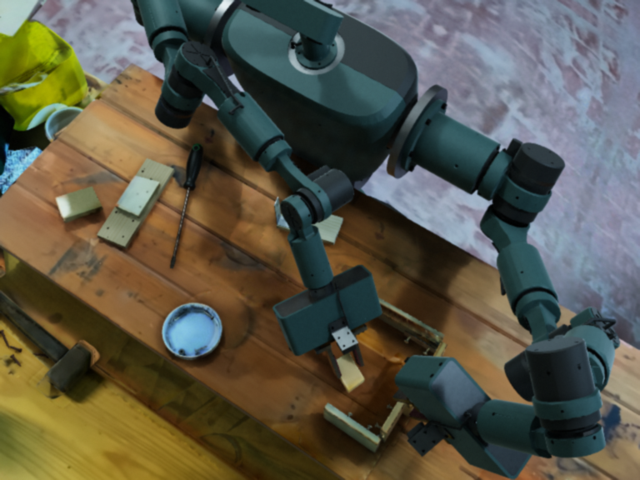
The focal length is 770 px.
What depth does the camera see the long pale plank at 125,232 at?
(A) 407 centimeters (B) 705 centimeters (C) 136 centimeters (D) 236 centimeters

(C)

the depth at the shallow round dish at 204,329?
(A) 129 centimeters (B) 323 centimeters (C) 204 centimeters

(A)

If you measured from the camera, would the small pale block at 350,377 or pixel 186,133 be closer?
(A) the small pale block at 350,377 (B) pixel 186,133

(A)

